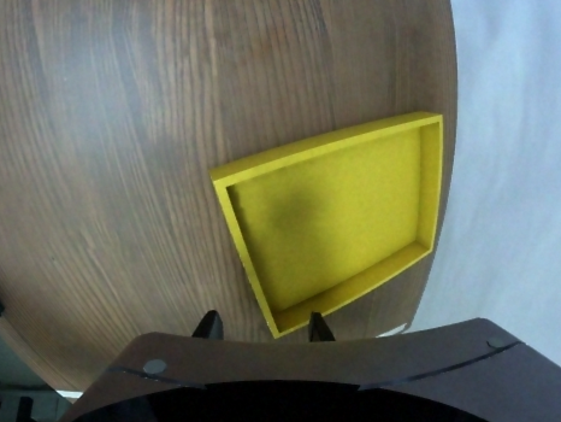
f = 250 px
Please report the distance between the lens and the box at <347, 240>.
About 32.4 cm
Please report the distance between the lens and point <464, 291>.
About 39.4 cm
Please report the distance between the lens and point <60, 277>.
About 20.2 cm
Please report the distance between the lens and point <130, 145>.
About 19.1 cm
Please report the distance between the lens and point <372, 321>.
About 45.3 cm
